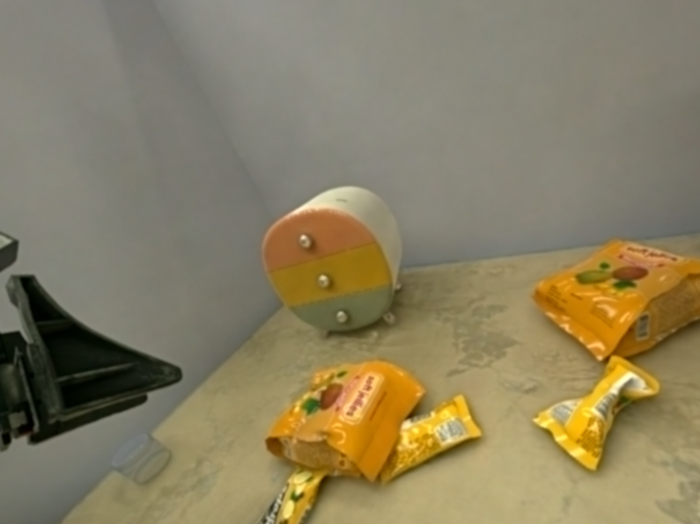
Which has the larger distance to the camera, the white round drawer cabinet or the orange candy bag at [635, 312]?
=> the white round drawer cabinet
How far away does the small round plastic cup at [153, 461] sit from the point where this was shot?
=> That's 446 mm.
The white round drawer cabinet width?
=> 255 mm, roughly.
